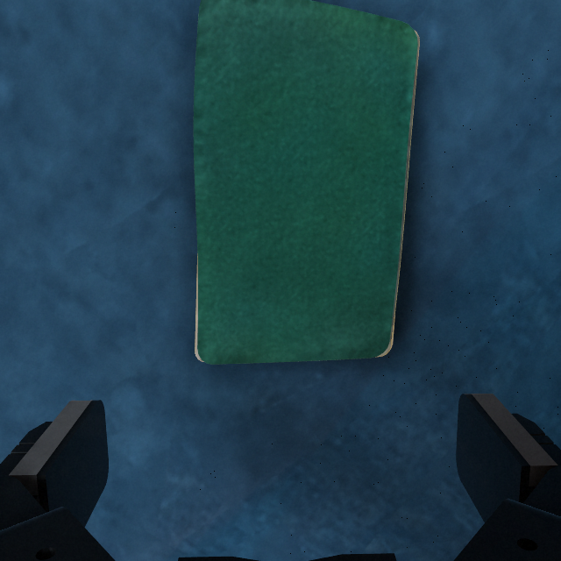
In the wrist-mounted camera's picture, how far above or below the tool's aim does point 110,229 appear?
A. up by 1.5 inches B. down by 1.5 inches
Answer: A
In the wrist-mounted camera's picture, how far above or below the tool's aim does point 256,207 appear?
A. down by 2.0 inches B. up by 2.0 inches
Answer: B
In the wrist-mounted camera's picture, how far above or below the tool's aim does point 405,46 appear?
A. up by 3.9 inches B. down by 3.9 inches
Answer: A
